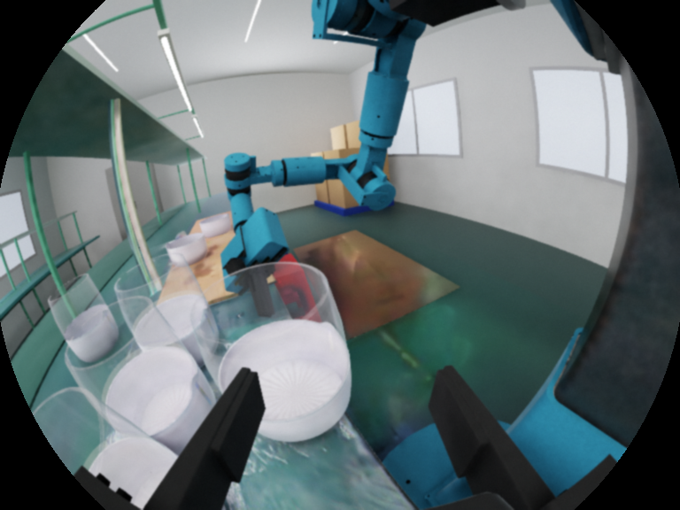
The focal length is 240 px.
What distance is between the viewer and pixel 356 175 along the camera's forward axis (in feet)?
1.718

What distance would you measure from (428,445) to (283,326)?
23.83 inches

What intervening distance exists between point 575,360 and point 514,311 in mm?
1625

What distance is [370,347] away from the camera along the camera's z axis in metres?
1.301

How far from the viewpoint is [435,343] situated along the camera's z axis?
1250 mm

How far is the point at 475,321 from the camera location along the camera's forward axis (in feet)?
4.392

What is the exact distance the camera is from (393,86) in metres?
0.349

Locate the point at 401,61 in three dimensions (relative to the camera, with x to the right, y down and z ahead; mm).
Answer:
(111, -348, 321)

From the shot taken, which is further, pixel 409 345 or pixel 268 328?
pixel 409 345

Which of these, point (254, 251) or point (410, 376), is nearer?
point (254, 251)

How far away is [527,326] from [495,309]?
0.902 feet

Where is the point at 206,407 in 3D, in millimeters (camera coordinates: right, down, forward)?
(-165, 190, 221)

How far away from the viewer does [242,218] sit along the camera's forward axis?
42.3 centimetres

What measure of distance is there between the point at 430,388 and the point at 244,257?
1070 mm

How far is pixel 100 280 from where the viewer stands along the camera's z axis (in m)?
0.746

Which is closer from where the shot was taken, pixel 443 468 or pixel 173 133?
pixel 443 468

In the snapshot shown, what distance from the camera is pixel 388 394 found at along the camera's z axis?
0.991 meters
